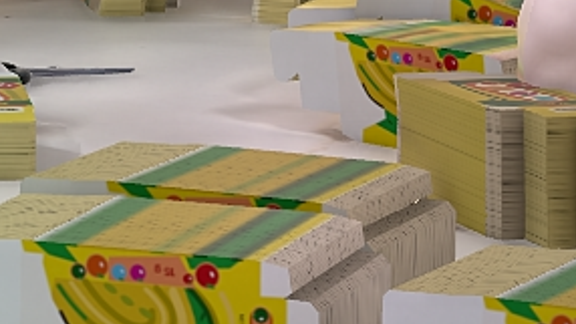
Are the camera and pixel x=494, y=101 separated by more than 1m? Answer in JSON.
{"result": true}
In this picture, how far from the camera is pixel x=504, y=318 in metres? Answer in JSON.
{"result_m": 1.59}
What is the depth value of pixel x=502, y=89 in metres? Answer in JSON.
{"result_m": 2.11}
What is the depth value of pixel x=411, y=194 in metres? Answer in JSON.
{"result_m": 1.86}
